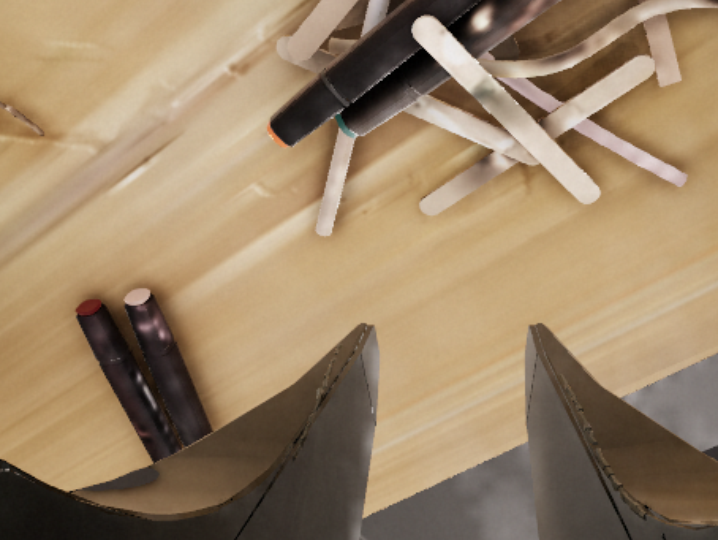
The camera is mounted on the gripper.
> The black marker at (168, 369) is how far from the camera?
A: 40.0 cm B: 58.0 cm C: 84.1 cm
A: 40.0 cm
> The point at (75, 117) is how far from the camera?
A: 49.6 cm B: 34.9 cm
B: 34.9 cm
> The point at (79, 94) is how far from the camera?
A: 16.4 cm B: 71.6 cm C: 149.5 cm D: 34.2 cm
D: 34.2 cm
